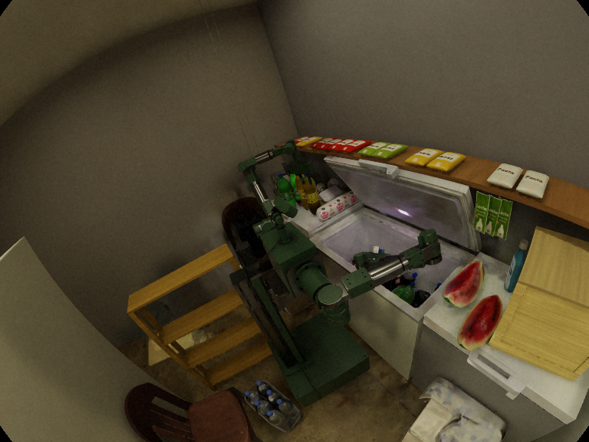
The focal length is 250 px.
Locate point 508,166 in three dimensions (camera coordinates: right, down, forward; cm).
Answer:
(82.2, -21.0, 68.0)

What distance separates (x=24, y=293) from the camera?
0.499 m

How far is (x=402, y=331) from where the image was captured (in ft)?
3.489

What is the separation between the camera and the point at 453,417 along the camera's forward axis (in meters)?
0.673

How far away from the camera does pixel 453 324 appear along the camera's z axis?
30.34 inches

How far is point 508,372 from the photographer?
501mm

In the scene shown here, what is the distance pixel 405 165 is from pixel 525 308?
776 millimetres

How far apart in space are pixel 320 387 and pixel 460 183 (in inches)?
50.80

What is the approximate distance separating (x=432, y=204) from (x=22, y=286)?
1.760 metres

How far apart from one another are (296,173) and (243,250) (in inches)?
26.92

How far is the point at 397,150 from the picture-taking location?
3.745 feet

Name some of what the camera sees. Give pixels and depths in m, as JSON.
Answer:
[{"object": "white fridge lid", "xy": [435, 202], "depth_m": 0.964}, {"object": "brown chair", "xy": [230, 423], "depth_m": 0.966}, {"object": "white patterned cloth", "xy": [475, 425], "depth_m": 0.569}, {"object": "packet", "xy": [531, 182], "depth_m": 0.553}, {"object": "red watermelon slice", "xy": [461, 283], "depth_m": 0.835}]

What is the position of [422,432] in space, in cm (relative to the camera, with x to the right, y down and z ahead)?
(55.1, 90.6, 68.0)

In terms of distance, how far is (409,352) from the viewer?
1.085m

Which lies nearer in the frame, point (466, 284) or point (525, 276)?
point (525, 276)

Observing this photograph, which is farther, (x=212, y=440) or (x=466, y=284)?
(x=212, y=440)

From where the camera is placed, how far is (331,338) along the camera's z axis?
1.497 metres

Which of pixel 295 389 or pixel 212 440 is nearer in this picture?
pixel 212 440
